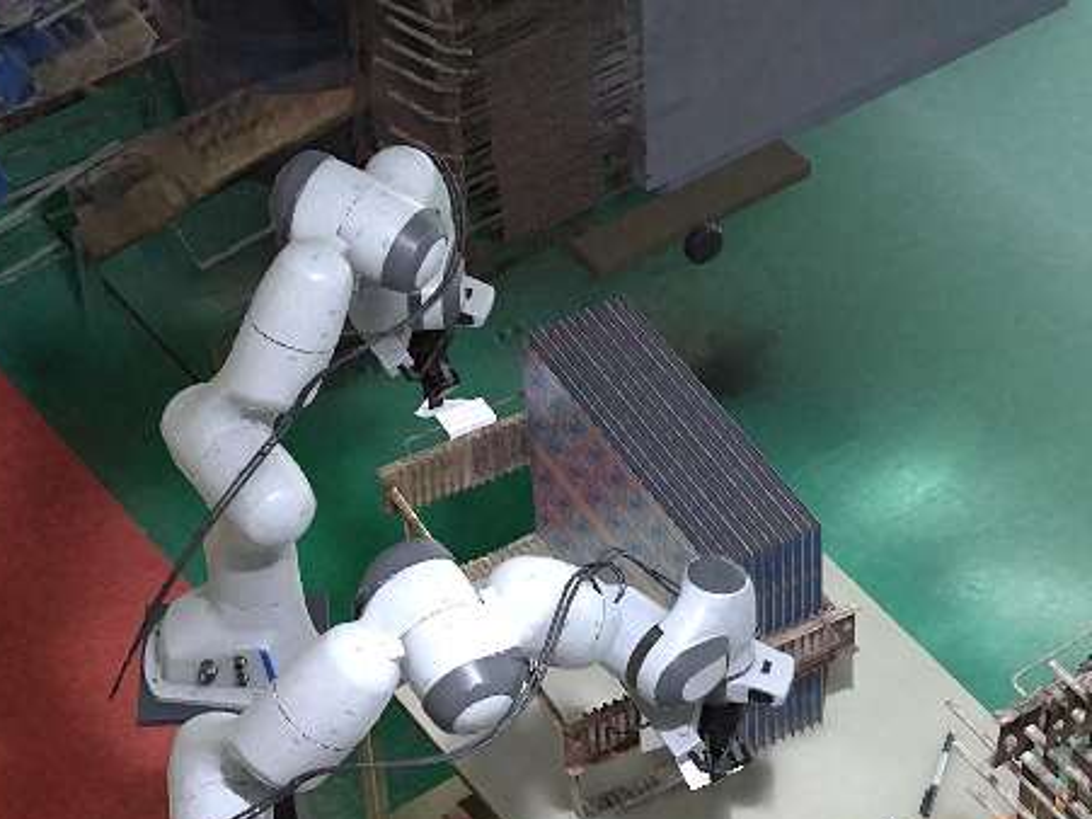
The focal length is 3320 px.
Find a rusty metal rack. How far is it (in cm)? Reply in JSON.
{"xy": [417, 468], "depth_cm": 438.8}
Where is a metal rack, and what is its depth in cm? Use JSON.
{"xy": [1064, 713], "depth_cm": 356.3}
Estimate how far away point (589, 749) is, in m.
4.089
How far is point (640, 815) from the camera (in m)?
4.220
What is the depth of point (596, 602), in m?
3.503
